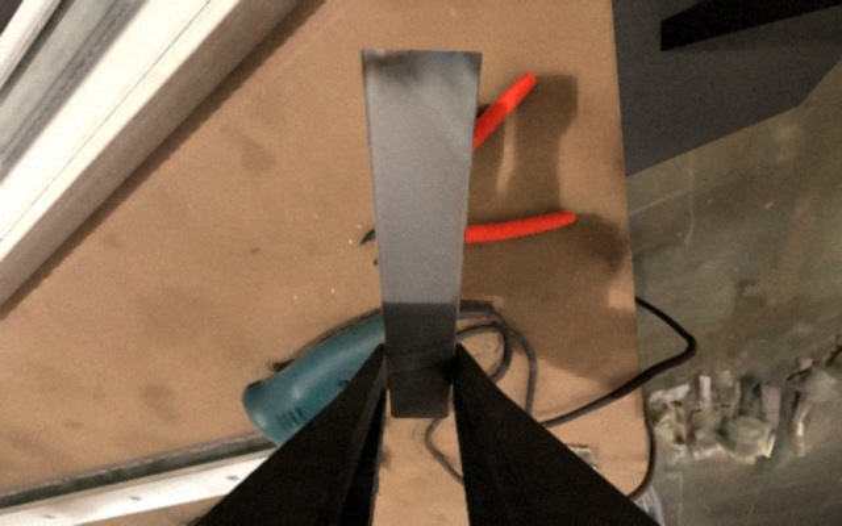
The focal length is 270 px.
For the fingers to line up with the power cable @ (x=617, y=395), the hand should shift 202 millimetres to the right.
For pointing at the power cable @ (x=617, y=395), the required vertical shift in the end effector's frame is down.
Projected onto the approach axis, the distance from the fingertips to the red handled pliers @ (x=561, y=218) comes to 99 millimetres.
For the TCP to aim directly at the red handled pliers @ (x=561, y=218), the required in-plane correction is 98 millimetres to the right and 24 millimetres up.
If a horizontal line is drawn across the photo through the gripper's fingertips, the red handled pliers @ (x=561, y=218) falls above it.
